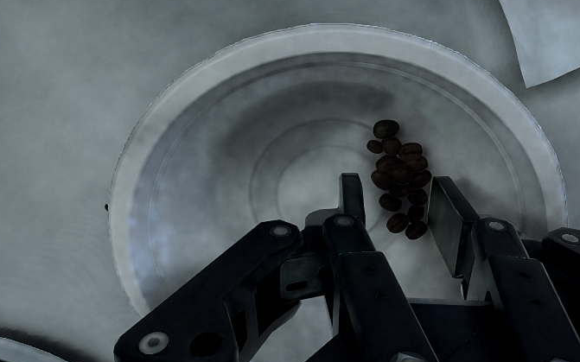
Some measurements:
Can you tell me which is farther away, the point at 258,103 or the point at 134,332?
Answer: point at 258,103
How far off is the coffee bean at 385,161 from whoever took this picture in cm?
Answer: 18.0
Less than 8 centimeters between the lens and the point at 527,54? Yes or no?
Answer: no
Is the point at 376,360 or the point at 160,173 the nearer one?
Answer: point at 376,360
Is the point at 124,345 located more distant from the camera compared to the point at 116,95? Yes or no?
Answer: no
